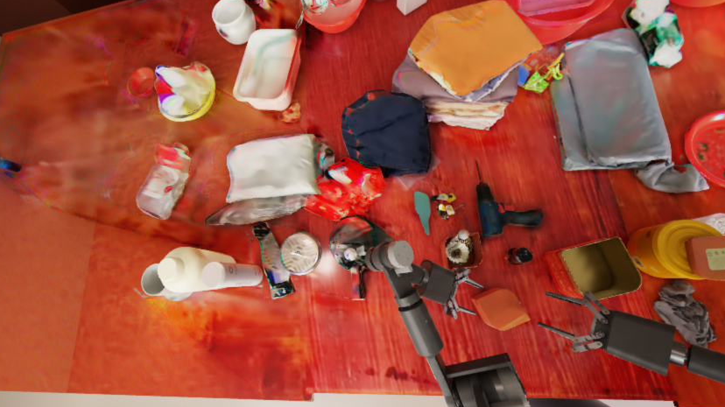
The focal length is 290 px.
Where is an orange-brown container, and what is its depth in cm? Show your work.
Location: (504, 314)
Opposite edges: (482, 318), (517, 299)
Size in the image = √((517 - 482)² + (318 - 299)²) = 40 px
Actual size ≈ 10.4 cm
Distance from the camera = focal length · actual size / size in the image = 290 · 10.4 / 40 = 75.4 cm
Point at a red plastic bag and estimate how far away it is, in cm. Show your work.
Location: (362, 183)
Opposite edges: (329, 219), (363, 164)
Size in the image = √((363 - 329)² + (219 - 164)²) = 65 px
Actual size ≈ 20.9 cm
Distance from the camera = focal length · actual size / size in the image = 290 · 20.9 / 65 = 93.2 cm
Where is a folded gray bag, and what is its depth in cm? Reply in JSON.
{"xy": [597, 128], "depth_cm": 84.4}
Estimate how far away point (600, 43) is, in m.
0.90
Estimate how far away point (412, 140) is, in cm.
89.1
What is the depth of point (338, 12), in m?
1.17
